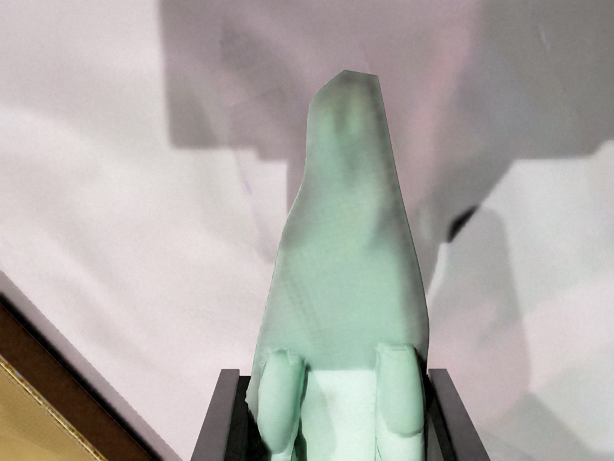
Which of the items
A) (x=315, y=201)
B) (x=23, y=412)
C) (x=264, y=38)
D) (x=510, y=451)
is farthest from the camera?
(x=510, y=451)

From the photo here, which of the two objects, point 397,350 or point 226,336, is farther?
point 226,336

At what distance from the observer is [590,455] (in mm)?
221

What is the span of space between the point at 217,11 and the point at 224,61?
0.53 inches

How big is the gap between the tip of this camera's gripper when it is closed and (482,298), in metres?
0.08

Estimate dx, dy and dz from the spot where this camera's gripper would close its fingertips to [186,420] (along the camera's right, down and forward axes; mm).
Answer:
(-49, 26, 77)

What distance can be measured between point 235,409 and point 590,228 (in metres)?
0.13

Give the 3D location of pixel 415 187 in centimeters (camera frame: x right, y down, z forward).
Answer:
(3.3, -1.3, 18.3)

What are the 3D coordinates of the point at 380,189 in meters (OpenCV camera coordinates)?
(0.014, -0.008, 0.115)

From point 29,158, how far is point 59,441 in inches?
3.54

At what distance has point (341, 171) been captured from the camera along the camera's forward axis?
0.12m

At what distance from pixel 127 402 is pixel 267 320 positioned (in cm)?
11.2

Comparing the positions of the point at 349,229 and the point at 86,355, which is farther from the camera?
the point at 86,355

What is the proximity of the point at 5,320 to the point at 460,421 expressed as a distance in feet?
0.48

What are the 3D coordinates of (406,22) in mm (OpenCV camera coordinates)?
(28, -58, 165)

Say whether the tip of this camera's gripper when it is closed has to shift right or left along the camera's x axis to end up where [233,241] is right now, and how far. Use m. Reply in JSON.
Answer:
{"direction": "left", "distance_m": 0.029}

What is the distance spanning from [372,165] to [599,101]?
0.327 ft

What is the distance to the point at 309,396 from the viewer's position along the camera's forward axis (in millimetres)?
129

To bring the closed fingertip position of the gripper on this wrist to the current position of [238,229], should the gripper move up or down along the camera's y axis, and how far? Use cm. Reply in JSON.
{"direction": "up", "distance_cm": 4.3}

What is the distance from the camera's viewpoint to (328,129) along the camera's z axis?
112 millimetres

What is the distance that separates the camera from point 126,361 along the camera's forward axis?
0.670 feet

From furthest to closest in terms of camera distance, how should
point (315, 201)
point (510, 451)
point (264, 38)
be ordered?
point (510, 451), point (264, 38), point (315, 201)

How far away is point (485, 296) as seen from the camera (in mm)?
197

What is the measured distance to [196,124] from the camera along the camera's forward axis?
0.17m

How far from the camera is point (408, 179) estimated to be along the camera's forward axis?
0.596 feet

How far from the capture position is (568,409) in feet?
0.70

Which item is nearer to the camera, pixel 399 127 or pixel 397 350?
pixel 397 350
